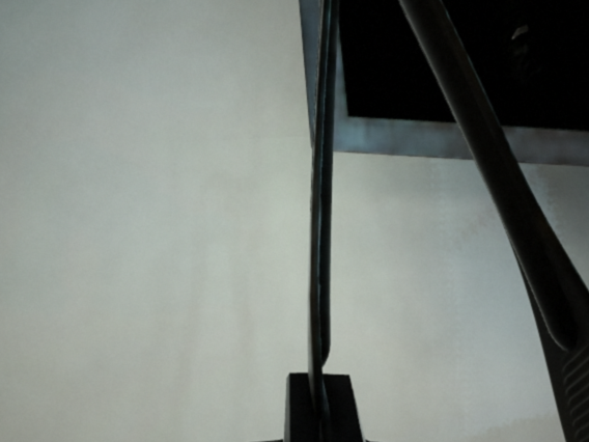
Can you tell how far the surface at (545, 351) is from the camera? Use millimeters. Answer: Approximately 198 millimeters.
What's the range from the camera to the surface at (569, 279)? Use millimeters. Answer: Approximately 185 millimeters.
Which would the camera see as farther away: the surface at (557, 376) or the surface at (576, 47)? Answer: The surface at (576, 47).
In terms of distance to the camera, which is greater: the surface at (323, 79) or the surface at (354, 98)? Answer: The surface at (354, 98).
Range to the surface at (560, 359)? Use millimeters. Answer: Approximately 192 millimeters.
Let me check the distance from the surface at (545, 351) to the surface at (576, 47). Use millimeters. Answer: Approximately 320 millimeters.
